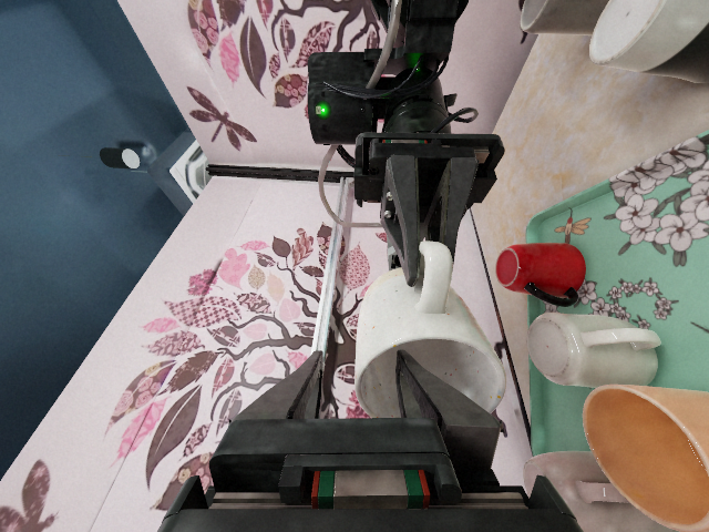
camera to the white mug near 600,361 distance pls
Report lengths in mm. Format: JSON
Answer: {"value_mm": 249}
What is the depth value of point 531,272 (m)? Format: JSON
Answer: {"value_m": 0.345}
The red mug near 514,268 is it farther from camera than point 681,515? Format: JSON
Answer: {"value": true}
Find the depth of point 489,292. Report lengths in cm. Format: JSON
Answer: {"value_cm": 63.8}
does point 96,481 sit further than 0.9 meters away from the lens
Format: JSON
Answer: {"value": false}
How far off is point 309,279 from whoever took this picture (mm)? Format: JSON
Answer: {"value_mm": 664}
